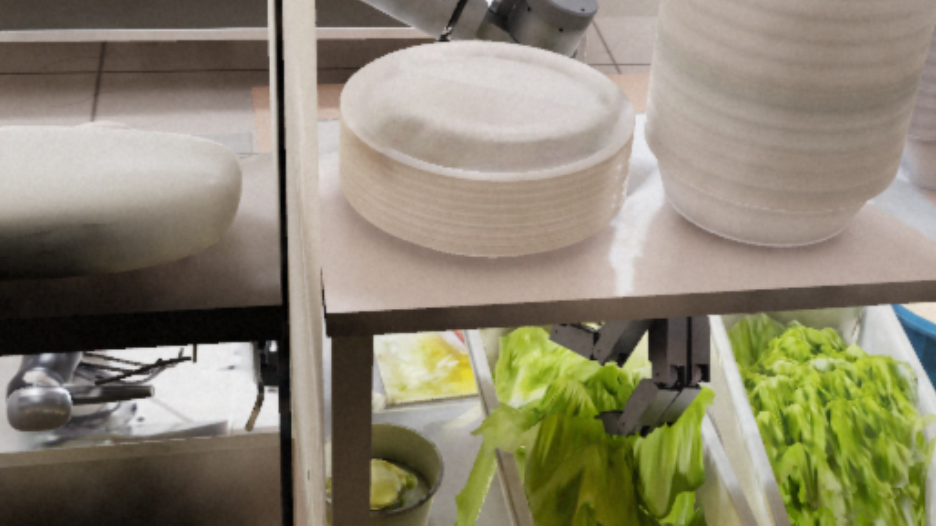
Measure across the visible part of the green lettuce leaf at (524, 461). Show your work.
Real size ~ 7.8 cm
Edges: (498, 407), (539, 491)
Size in pixels = sqrt((539 - 498)**2 + (491 - 407)**2) = 93 px
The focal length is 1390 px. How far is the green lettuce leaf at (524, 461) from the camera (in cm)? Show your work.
Distance from the camera = focal length * real size / size in pixels = 1390 * 7.8 / 93 = 116.6 cm
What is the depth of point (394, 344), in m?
1.375
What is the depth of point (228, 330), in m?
0.997
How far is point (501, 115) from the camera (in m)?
0.915
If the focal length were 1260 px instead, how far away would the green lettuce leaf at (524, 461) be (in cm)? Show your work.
Distance from the camera = focal length * real size / size in pixels = 1260 * 7.8 / 93 = 105.7 cm
